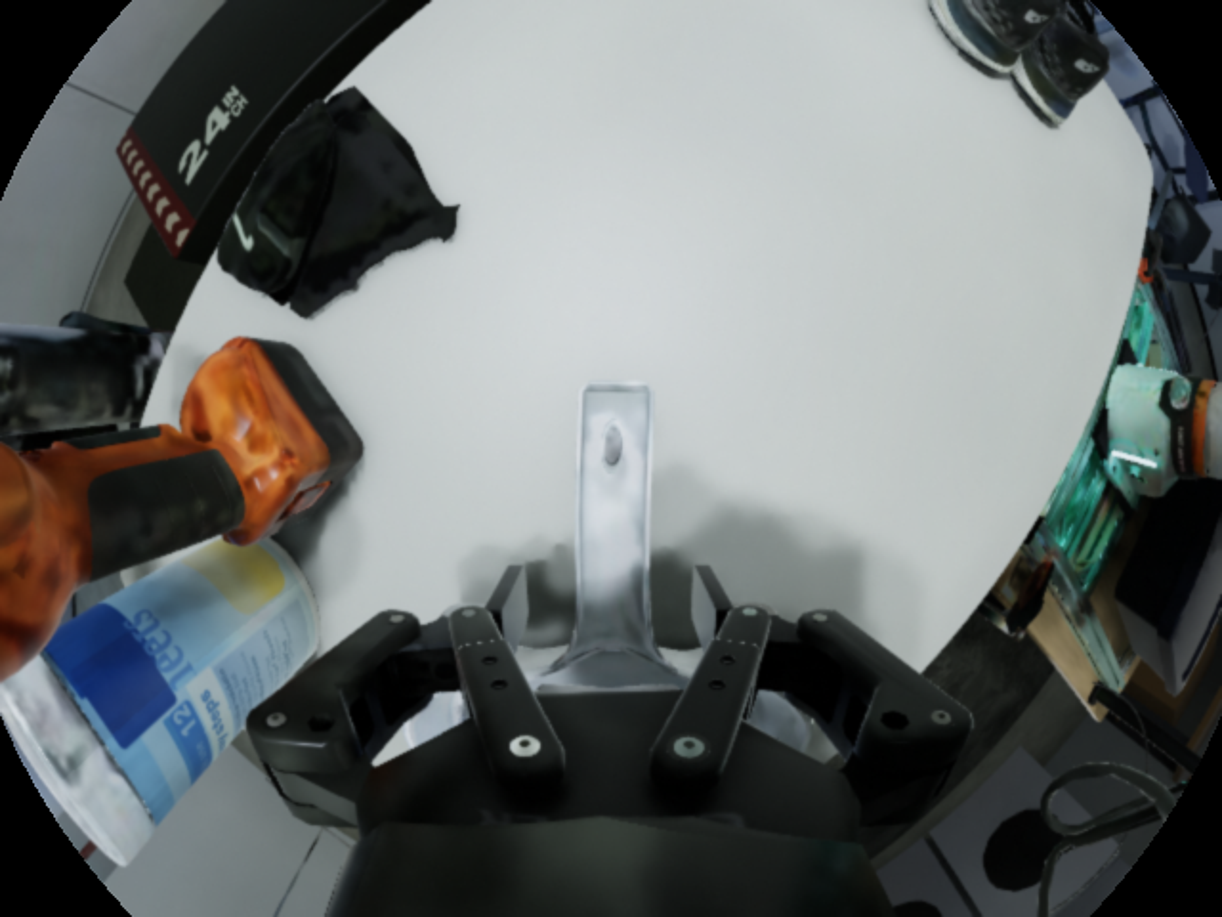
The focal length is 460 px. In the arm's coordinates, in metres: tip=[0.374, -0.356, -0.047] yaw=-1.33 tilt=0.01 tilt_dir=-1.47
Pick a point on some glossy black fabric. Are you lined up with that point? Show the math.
Glossy black fabric: at (273, 218)
Going straight down, the gripper lands at: (608, 558)
Offset right in the image ~ -0.185 m
Offset up in the image ~ 0.175 m
Image right, in the arm's axes = (cos(yaw), sin(yaw)) = (cos(-1.33), sin(-1.33)) = (0.238, -0.971)
Image up, in the arm's axes = (-sin(yaw), cos(yaw)) = (0.971, 0.238)
Move = offset right * image right + offset up * image up = -0.185 * (0.238, -0.971) + 0.175 * (0.971, 0.238) = (0.126, 0.221) m
New position = tip + move = (0.374, -0.356) + (0.126, 0.221) = (0.500, -0.135) m
Length of the move = sqrt(0.126**2 + 0.221**2) = 0.254 m
Lined up (within 0.02 m)? 0.254 >= 0.02, so no
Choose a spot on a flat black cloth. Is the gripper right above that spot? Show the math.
Flat black cloth: at (373, 216)
Going straight down, the gripper lands at: (608, 558)
Offset right in the image ~ -0.133 m
Offset up in the image ~ 0.175 m
Image right, in the arm's axes = (cos(yaw), sin(yaw)) = (cos(-1.33), sin(-1.33)) = (0.238, -0.971)
Image up, in the arm's axes = (-sin(yaw), cos(yaw)) = (0.971, 0.238)
Move = offset right * image right + offset up * image up = -0.133 * (0.238, -0.971) + 0.175 * (0.971, 0.238) = (0.138, 0.171) m
New position = tip + move = (0.374, -0.356) + (0.138, 0.171) = (0.512, -0.185) m
Length of the move = sqrt(0.138**2 + 0.171**2) = 0.220 m
Lined up (within 0.02 m)? 0.220 >= 0.02, so no
